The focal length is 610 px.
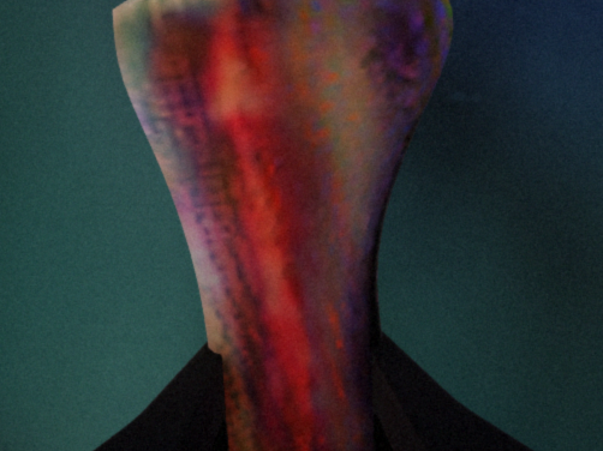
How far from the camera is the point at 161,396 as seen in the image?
8.2 cm

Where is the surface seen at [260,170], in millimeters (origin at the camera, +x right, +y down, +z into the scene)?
(-6, -8, 93)

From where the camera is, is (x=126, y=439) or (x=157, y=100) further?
(x=157, y=100)

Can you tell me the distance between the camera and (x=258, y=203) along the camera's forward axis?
93 millimetres

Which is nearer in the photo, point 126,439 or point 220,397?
point 126,439

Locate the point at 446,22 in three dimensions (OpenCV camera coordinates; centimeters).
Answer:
(2.1, -3.0, 9.1)

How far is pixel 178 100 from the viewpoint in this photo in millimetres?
91

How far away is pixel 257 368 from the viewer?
9.6 centimetres

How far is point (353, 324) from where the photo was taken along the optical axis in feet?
0.313

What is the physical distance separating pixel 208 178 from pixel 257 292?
0.062ft

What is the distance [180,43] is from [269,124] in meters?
0.017

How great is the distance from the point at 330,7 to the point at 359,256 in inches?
1.44

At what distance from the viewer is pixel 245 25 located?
0.283 ft

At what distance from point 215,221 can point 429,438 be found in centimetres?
4.5

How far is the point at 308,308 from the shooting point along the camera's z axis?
3.71 inches

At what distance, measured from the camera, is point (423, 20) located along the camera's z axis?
0.089 meters

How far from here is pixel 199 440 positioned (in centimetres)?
7.8

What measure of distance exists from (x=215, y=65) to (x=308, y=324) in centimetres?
4.1

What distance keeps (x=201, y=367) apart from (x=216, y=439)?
0.051 ft

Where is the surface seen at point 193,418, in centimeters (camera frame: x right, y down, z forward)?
(-1.3, 2.4, 7.5)

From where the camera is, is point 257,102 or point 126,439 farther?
point 257,102
